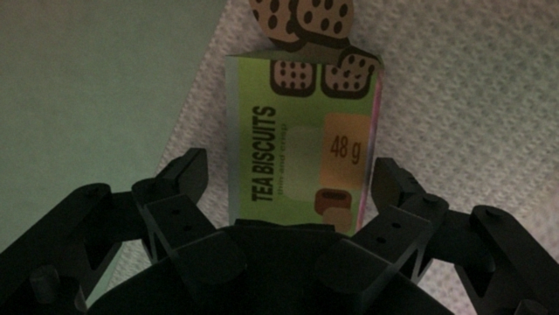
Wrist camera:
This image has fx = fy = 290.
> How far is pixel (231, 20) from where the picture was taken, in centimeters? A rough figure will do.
17 centimeters
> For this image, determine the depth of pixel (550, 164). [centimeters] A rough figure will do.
19 centimeters
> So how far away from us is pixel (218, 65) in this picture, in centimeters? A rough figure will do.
18 centimeters
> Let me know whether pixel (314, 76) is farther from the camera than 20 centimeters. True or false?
False
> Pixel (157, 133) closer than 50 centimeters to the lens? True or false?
False
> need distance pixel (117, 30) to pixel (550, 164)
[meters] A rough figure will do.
1.02 meters
